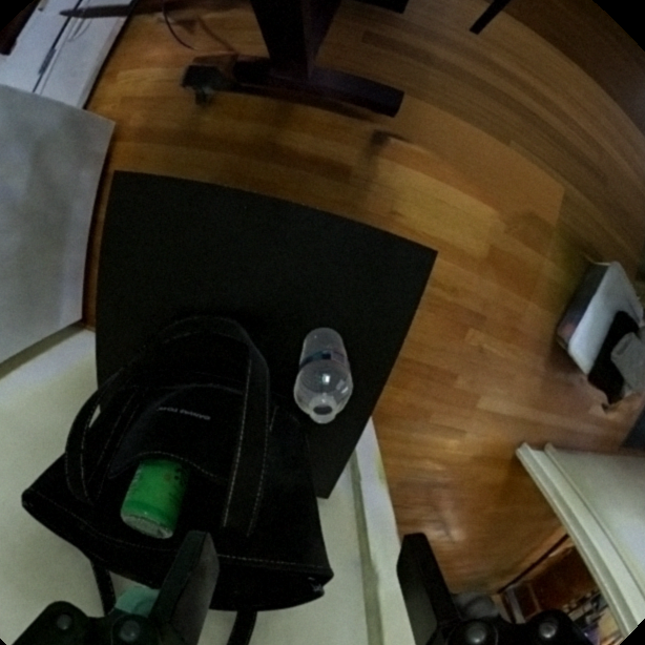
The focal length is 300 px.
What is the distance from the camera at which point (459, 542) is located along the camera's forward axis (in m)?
1.36

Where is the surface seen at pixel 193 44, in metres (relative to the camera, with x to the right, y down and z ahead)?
(-0.414, -0.935, 0.630)

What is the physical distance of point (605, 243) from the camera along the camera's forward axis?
0.83 meters

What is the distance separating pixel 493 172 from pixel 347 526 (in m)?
1.08

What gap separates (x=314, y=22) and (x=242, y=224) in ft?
2.27

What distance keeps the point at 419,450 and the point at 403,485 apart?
0.22 m

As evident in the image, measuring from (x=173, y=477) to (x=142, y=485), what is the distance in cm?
4.0

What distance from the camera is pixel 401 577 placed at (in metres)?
0.07

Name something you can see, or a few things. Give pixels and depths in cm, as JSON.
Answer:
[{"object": "black tote bag", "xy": [77, 493], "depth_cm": 23.3}, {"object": "storage bin", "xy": [590, 283], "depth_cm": 83.8}, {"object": "clear water bottle", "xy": [330, 396], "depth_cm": 29.9}]

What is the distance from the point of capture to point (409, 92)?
709 mm

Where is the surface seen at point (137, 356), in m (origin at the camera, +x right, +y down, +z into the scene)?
(-0.260, 0.046, 0.364)

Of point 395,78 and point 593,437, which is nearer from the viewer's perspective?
point 395,78

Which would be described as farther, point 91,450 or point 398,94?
point 398,94

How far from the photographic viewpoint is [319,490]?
576 mm

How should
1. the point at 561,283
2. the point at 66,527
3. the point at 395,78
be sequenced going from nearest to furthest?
the point at 66,527
the point at 395,78
the point at 561,283

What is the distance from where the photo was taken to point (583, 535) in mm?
580

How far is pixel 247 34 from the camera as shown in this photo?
0.63m

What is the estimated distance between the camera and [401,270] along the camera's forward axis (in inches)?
17.28
